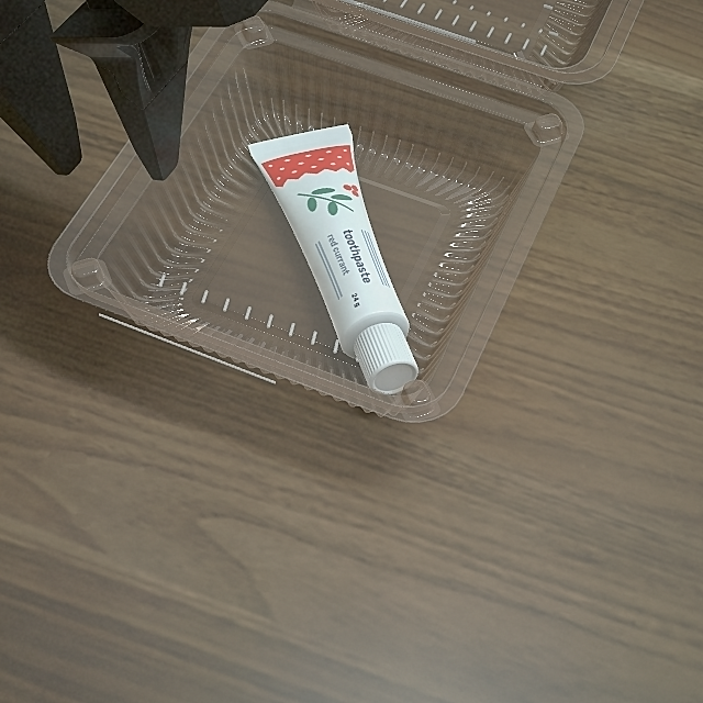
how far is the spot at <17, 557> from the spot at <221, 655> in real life roughly 7.1 centimetres
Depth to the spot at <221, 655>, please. roughly 44.0 centimetres
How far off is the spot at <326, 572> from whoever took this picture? roughly 45.7 centimetres
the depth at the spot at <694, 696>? roughly 43.9 centimetres
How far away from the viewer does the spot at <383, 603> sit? roughly 45.2 centimetres
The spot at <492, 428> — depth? roughly 49.0 centimetres
